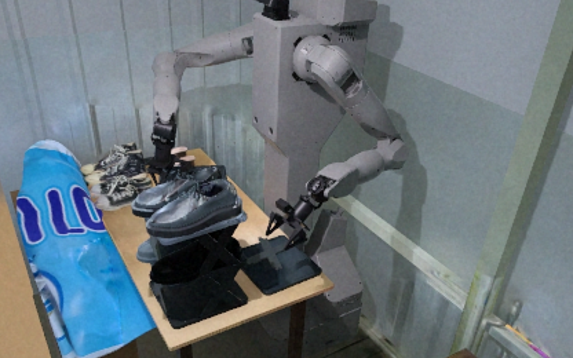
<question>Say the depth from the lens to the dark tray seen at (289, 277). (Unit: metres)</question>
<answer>1.81</answer>
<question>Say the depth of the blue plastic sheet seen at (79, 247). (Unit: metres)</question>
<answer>1.93</answer>
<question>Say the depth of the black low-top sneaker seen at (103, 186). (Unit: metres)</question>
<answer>2.22</answer>
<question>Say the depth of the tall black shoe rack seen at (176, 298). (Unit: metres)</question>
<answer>1.69</answer>
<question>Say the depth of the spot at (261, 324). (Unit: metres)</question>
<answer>2.30</answer>
